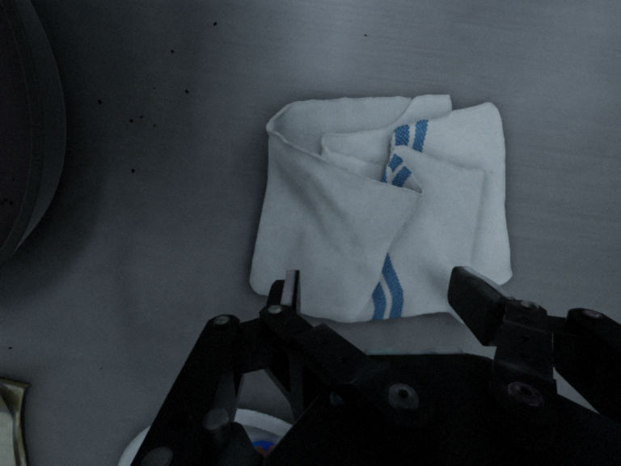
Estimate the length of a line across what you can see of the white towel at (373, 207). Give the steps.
Real size ≈ 18.7 cm
Edge pixels: (262, 206), (504, 210)
Size in the image = √((504 − 262)² + (210 − 206)²) = 242 px
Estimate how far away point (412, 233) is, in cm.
22.1
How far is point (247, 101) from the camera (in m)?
0.218
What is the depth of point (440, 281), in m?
0.228
